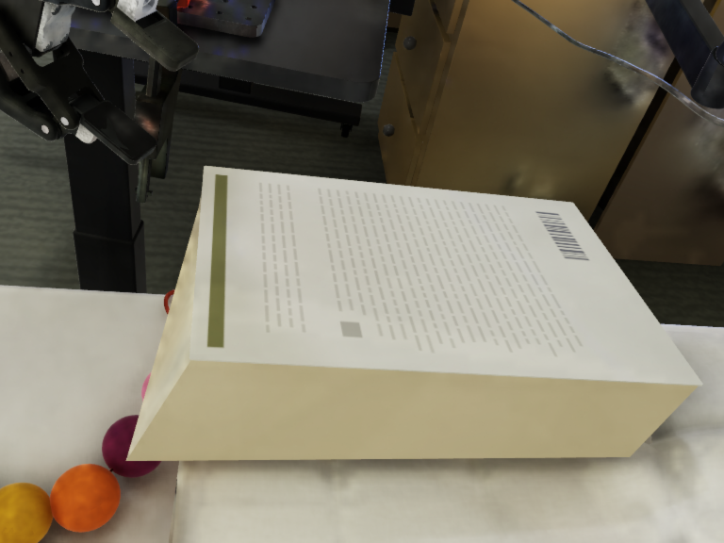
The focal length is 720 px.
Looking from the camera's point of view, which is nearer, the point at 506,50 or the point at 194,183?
the point at 506,50

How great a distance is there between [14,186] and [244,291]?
143.8 cm

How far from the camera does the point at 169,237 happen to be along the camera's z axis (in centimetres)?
149.9

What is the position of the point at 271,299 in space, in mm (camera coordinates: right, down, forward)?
(-36, 11, 282)

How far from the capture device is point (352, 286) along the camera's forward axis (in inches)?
11.83

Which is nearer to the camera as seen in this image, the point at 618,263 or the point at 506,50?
the point at 506,50

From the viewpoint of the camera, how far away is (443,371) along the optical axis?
27.0 cm

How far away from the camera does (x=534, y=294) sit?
1.066 ft

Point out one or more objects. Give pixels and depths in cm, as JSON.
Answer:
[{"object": "cream book", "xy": [452, 332], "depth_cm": 29.0}]

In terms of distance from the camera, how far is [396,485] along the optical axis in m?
0.288

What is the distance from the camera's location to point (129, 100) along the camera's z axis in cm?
80.3

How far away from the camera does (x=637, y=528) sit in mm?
294

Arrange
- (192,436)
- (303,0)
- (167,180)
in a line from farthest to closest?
(167,180)
(303,0)
(192,436)

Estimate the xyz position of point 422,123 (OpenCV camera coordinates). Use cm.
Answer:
(12.0, -29.3, 142.6)

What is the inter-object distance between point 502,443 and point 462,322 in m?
0.051

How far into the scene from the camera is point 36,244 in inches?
55.74

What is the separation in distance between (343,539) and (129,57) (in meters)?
0.473

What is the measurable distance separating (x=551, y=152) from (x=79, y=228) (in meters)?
0.951
